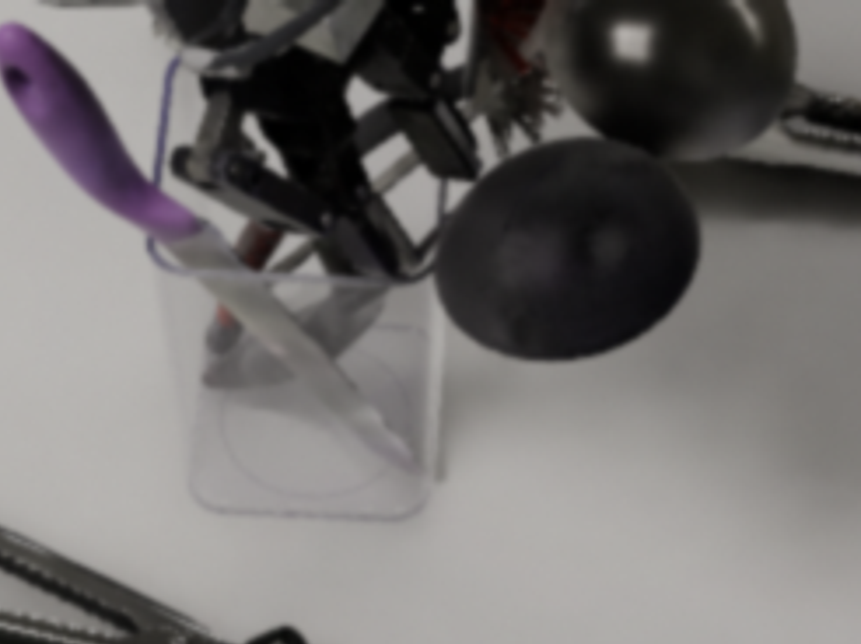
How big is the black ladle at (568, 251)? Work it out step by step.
Actual size ~ 8.7 cm
Edges: (478, 342), (659, 161)
Apparent size = sqrt((659 - 478)**2 + (342 - 161)**2) = 256 px
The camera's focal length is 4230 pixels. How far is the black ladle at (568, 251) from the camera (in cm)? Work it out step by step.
Depth = focal length * actual size / apparent size = 4230 * 8.7 / 256 = 143.8 cm
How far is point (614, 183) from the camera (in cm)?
140.5
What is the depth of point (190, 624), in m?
1.607
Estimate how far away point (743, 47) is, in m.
1.436
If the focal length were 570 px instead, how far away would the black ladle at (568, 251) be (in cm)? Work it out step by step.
Depth = focal length * actual size / apparent size = 570 * 8.7 / 256 = 19.4 cm
